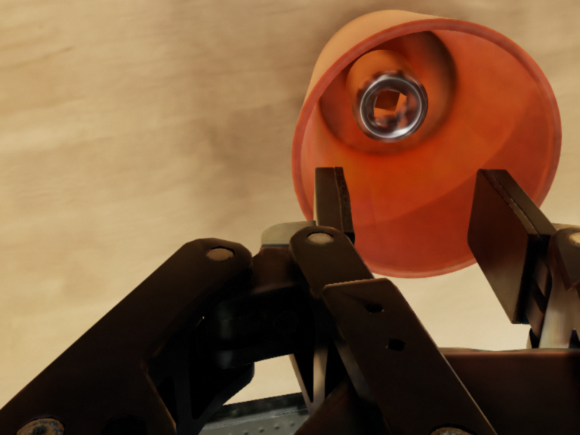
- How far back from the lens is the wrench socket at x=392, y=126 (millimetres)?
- 243 mm
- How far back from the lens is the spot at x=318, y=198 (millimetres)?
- 148 mm
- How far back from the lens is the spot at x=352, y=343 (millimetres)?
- 90 mm
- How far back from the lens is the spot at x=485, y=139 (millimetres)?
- 231 mm
